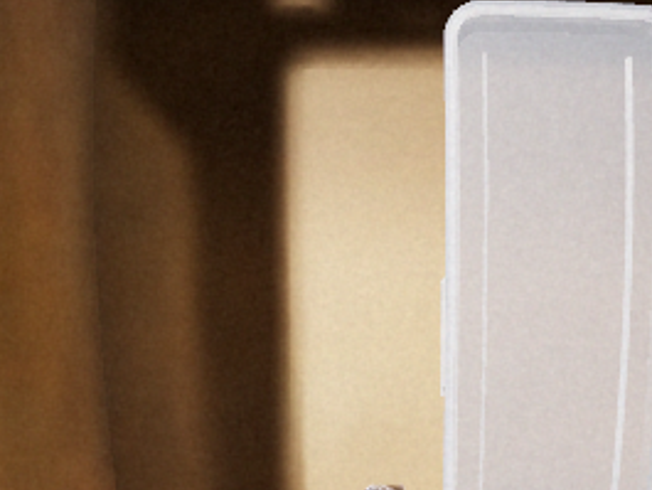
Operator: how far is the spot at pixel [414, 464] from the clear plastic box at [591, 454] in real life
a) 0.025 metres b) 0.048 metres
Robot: b) 0.048 metres
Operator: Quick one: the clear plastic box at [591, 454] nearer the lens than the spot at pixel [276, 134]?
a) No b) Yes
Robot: b) Yes
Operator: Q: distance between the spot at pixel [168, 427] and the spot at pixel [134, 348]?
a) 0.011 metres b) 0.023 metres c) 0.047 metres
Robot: b) 0.023 metres
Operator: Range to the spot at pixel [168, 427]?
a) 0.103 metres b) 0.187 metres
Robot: b) 0.187 metres
